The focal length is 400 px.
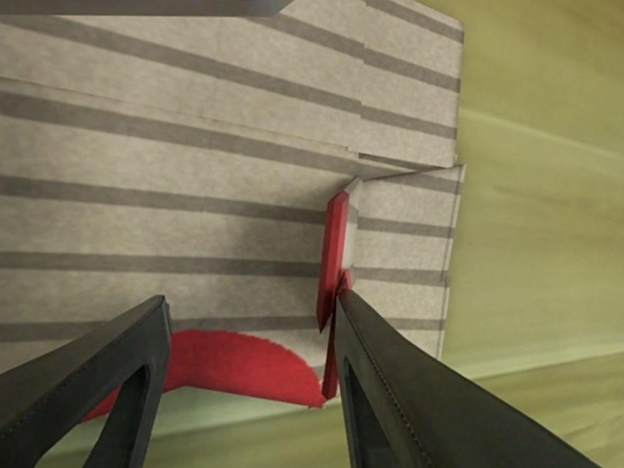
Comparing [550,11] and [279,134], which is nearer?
[279,134]

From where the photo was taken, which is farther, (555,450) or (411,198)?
(411,198)

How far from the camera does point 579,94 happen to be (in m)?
0.322

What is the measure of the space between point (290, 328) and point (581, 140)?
286 mm

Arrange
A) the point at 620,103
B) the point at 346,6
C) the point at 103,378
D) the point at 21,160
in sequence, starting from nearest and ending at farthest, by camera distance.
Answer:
1. the point at 103,378
2. the point at 21,160
3. the point at 346,6
4. the point at 620,103

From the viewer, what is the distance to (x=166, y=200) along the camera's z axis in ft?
0.504

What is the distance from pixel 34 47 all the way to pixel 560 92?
1.089 ft

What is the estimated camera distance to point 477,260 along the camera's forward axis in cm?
26.6

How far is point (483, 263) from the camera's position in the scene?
0.269m

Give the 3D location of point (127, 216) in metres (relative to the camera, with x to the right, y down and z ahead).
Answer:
(-0.070, -0.007, 0.148)

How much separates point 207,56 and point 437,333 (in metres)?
0.189

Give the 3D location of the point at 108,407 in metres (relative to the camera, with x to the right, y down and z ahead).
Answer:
(-0.079, 0.067, 0.148)

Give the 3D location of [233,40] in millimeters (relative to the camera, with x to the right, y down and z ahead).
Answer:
(-31, -76, 158)

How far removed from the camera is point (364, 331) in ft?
0.248

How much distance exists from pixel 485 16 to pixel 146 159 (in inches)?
9.20

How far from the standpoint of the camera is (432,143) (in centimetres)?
21.7

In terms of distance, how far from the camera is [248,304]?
0.177m

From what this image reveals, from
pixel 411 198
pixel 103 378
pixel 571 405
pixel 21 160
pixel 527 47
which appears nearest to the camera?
pixel 103 378

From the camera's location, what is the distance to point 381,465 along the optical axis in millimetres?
82

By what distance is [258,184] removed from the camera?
17.2cm

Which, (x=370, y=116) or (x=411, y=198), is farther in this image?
(x=411, y=198)

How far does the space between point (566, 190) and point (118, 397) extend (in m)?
0.340

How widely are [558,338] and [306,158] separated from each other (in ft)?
0.877
